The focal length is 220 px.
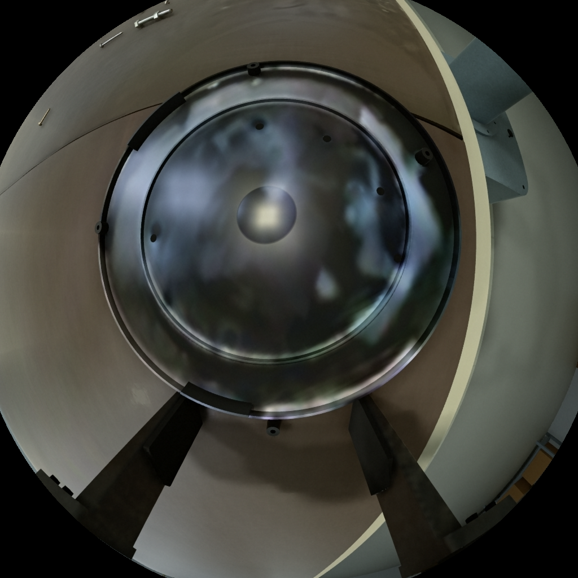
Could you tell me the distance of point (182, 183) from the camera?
9.2 centimetres

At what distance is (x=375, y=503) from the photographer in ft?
0.39

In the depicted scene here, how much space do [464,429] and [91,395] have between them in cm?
154.6

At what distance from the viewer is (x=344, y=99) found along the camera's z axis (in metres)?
0.08

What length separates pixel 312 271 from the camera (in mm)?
96

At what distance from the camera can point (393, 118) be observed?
0.08 meters

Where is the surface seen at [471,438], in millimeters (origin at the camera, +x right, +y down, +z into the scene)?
(1165, 959, 787)

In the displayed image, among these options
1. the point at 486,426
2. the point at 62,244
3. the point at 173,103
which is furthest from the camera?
the point at 486,426

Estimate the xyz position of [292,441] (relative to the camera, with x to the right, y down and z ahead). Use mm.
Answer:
(2, 91, 107)

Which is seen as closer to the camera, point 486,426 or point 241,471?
point 241,471

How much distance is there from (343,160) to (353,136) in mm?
17

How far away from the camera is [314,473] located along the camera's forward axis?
0.11 meters

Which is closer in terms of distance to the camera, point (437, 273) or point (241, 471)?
point (437, 273)

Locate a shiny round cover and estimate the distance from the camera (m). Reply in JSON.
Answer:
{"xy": [329, 216], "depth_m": 0.093}

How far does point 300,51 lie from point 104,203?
0.528ft

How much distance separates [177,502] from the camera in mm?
124

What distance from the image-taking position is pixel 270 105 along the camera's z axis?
0.284 ft

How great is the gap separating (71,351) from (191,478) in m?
0.14
